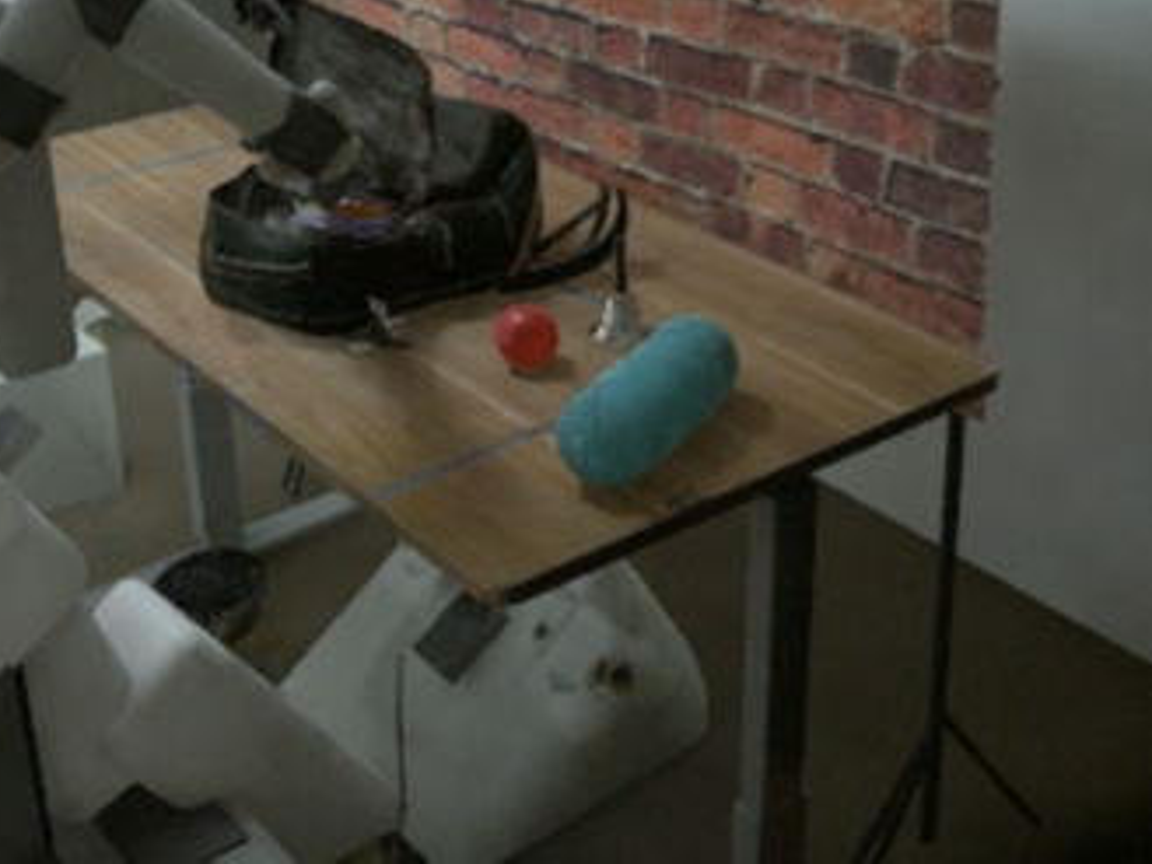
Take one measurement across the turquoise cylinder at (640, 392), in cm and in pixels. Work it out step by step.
Physical span ≈ 10.4 cm
Endpoints: (617, 364), (680, 440)
Apparent span = sqrt((680 - 617)^2 + (440 - 364)^2) = 99 px
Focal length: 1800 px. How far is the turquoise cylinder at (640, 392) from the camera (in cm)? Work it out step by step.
Depth = focal length * physical span / apparent span = 1800 * 10.4 / 99 = 189.1 cm
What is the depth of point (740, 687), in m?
2.97
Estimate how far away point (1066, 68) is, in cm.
280.5
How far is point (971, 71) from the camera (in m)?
2.07
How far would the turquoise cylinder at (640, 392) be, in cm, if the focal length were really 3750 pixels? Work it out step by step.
Depth = focal length * physical span / apparent span = 3750 * 10.4 / 99 = 393.9 cm
